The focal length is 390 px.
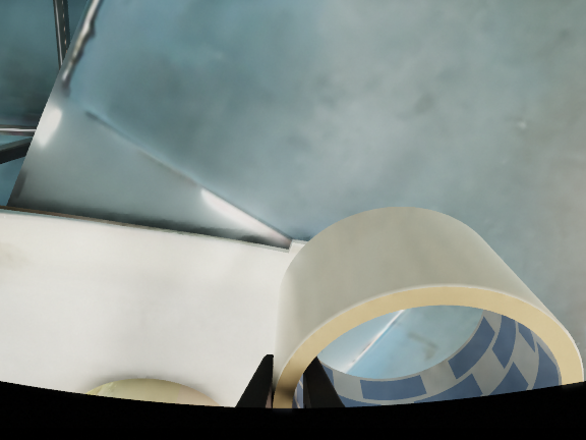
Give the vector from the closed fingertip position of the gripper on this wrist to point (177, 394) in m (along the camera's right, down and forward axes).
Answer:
(-0.077, 0.071, 0.139)

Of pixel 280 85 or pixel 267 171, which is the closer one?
pixel 280 85

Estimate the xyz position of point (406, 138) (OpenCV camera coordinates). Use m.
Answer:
(0.065, -0.047, 0.227)

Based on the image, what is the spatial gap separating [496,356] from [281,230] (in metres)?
0.14

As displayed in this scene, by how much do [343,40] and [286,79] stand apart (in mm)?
36

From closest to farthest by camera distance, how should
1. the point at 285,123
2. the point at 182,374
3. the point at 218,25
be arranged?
the point at 218,25, the point at 285,123, the point at 182,374

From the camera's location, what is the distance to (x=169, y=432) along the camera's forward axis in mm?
19

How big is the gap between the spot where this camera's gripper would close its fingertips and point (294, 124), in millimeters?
138

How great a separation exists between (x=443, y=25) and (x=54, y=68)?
100.9cm

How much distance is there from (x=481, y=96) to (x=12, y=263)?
291mm

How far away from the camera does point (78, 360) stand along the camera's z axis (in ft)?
0.88

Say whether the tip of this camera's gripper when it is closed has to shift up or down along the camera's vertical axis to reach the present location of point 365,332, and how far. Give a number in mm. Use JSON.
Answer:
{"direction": "down", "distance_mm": 33}

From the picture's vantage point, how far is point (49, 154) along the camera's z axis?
22.9 cm

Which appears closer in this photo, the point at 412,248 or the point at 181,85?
the point at 412,248

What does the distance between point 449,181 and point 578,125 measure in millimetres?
76

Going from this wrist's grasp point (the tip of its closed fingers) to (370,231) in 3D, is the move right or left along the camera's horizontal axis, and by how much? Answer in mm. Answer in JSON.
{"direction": "right", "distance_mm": 25}

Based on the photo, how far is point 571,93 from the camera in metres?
0.22

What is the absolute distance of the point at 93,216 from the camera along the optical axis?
246 mm

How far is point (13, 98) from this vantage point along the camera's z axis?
3.159 feet

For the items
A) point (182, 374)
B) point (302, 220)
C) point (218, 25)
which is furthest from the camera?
point (182, 374)

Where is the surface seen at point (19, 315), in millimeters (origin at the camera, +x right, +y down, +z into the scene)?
(-176, 61, 254)

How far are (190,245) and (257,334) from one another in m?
0.07

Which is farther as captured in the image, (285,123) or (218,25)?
(285,123)

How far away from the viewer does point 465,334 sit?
28.7 centimetres

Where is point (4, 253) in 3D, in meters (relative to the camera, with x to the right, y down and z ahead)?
(-0.173, 0.020, 0.237)

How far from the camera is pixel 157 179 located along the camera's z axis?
236 millimetres

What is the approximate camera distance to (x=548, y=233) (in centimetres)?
25.3
